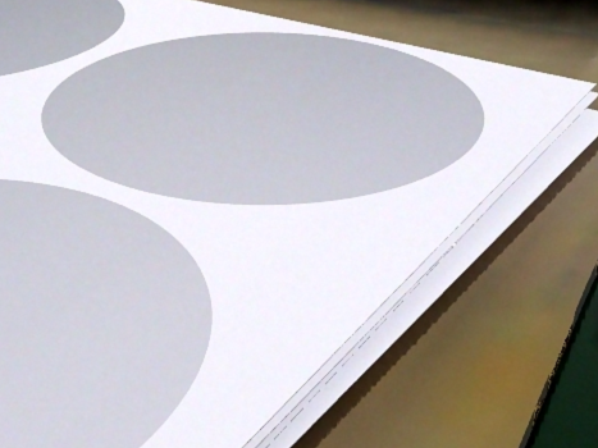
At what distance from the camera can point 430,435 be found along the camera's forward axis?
0.395ft

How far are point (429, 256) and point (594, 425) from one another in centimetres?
3.4

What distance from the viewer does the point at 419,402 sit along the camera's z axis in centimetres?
12.6

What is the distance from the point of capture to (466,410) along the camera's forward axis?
0.125 metres

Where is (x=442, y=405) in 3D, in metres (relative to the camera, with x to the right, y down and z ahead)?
(0.018, 0.023, 0.126)

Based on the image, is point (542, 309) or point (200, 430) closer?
point (200, 430)

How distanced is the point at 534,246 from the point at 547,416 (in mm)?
38

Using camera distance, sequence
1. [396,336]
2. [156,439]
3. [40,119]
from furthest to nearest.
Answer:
[40,119] > [396,336] > [156,439]

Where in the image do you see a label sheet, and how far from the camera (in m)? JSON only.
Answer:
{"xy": [279, 309], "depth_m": 0.131}

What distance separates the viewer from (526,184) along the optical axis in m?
0.173

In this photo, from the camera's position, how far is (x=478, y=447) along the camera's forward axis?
0.119 metres

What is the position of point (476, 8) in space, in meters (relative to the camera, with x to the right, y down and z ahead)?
(0.049, -0.059, 0.273)

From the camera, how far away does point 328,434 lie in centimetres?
12.1

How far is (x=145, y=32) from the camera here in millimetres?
228

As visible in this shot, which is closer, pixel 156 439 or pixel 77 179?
pixel 156 439

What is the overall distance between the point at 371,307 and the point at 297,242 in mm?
20

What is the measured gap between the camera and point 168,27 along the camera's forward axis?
0.761 ft

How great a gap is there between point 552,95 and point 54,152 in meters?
0.098

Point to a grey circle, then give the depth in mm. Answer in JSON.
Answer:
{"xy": [220, 147], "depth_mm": 174}
